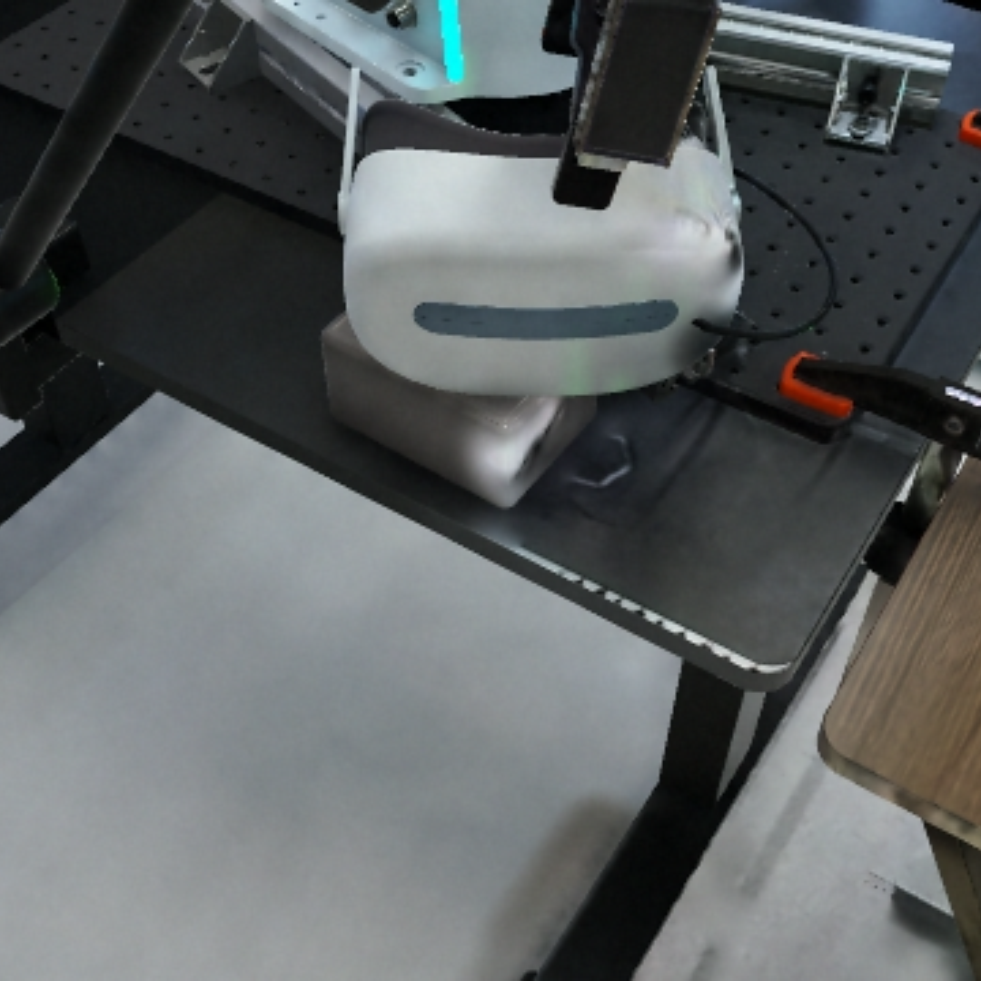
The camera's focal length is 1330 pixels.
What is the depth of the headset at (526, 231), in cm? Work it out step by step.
Actual size ≈ 16.4 cm
Edge pixels: (340, 233), (737, 230)
Size in the image = √((737 - 340)² + (233 - 230)²) = 397 px
Distance = focal length × actual size / size in the image = 1330 × 16.4 / 397 = 54.9 cm
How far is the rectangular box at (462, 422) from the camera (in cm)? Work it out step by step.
Actual size ≈ 11.8 cm
Edge pixels: (327, 377), (558, 455)
Size in the image = √((558 - 327)² + (455 - 377)²) = 244 px
Distance = focal length × actual size / size in the image = 1330 × 11.8 / 244 = 64.3 cm
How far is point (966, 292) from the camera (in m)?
0.751
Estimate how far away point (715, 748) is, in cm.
112.6
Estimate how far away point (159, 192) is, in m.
0.796
